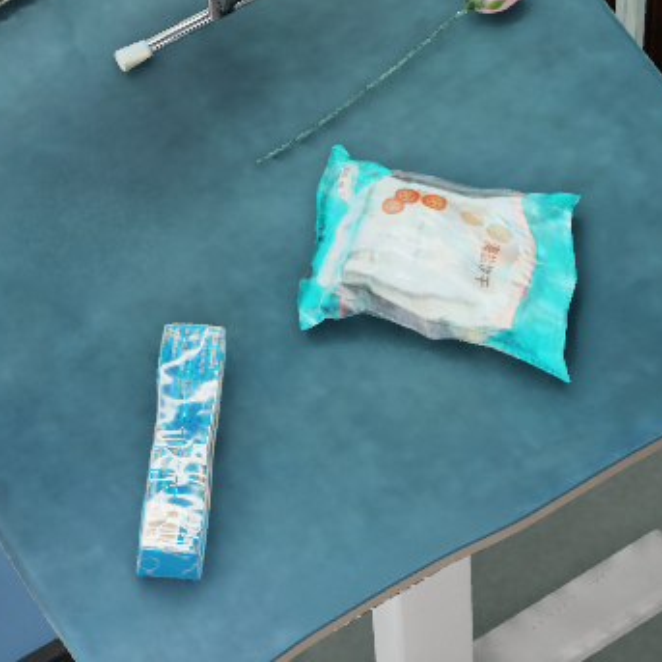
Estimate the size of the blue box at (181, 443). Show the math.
Real size ≈ 20.9 cm
Endpoints: (168, 576), (194, 324)
Size in pixels = √((194 − 168)² + (576 − 324)²) = 253 px
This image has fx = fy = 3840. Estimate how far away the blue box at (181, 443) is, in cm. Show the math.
Distance from the camera = focal length × real size ÷ size in pixels = 3840 × 20.9 ÷ 253 = 317.2 cm
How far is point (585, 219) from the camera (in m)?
3.170
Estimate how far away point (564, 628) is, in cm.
374.0
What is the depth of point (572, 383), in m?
3.089
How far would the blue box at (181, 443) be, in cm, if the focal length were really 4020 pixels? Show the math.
Distance from the camera = focal length × real size ÷ size in pixels = 4020 × 20.9 ÷ 253 = 332.1 cm
